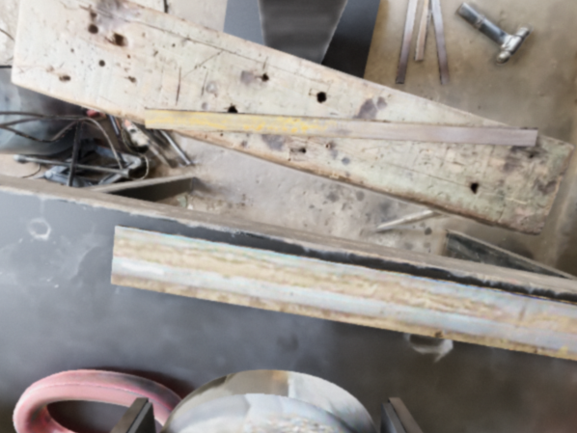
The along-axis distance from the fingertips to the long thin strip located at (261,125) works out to 34.5 centimetres.
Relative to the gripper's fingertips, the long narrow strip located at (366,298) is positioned 4.8 centimetres right, 2.6 centimetres up and 4.4 centimetres forward.
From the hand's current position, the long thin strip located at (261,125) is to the left.
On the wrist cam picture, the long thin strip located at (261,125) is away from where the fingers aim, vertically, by 18.3 centimetres up.
